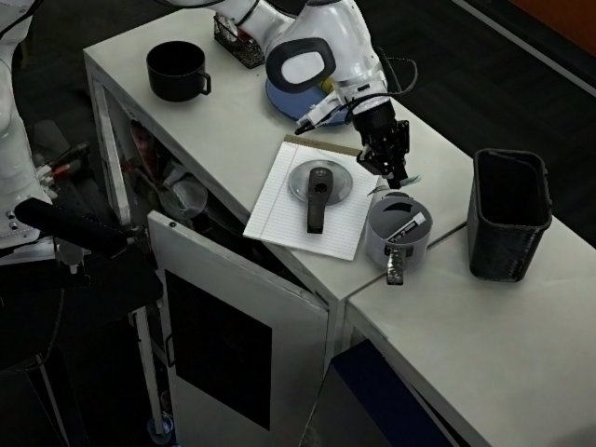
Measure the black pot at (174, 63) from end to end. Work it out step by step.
Actual span ≈ 12.5 cm
Opposite edges: (149, 78), (204, 64)
Span in pixels = √((204 - 149)² + (78 - 64)²) = 57 px
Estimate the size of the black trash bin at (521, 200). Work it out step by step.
Actual span ≈ 24.3 cm
Opposite edges: (504, 281), (514, 150)
Span in pixels = √((514 - 504)² + (281 - 150)²) = 131 px
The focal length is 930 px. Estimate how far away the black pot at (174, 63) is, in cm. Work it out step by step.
Depth = focal length · actual span / span in pixels = 930 · 12.5 / 57 = 203.9 cm
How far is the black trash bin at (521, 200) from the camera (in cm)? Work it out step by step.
Depth = focal length · actual span / span in pixels = 930 · 24.3 / 131 = 172.5 cm
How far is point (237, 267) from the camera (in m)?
1.814
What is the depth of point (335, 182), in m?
1.842
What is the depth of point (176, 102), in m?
2.027
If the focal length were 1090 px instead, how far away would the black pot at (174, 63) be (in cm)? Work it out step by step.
Depth = focal length · actual span / span in pixels = 1090 · 12.5 / 57 = 239.0 cm
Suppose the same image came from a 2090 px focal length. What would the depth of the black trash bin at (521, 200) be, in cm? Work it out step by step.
Depth = focal length · actual span / span in pixels = 2090 · 24.3 / 131 = 387.7 cm
